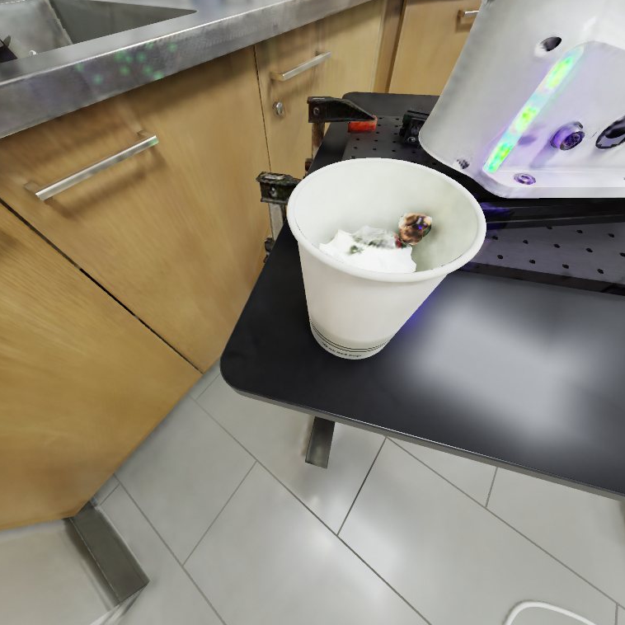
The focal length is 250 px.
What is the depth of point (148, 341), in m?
0.58
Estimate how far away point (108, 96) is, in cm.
30.2
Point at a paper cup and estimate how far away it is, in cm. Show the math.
Position in the image: (336, 304)
Opposite edges: (306, 300), (435, 170)
Size in the image = sqrt((435 - 306)**2 + (300 - 170)**2) = 183 px
Real size ~ 9.6 cm
Distance = focal length * real size / size in the image = 250 * 9.6 / 183 = 13.1 cm
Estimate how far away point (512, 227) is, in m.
0.24
